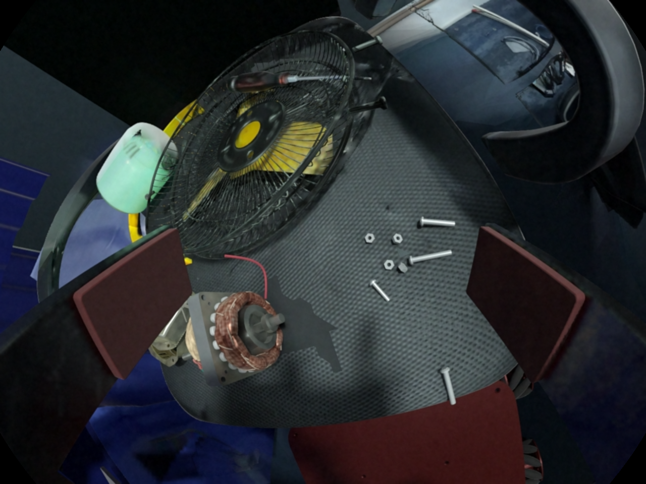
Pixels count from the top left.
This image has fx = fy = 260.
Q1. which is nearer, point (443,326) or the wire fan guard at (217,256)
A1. point (443,326)

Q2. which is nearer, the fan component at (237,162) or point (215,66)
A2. the fan component at (237,162)

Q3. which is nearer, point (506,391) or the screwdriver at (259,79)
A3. the screwdriver at (259,79)

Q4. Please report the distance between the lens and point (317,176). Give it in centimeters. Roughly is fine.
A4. ~26 cm

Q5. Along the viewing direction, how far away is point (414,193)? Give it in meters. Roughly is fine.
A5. ~0.21 m

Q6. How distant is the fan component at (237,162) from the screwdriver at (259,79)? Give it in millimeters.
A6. ~107 mm

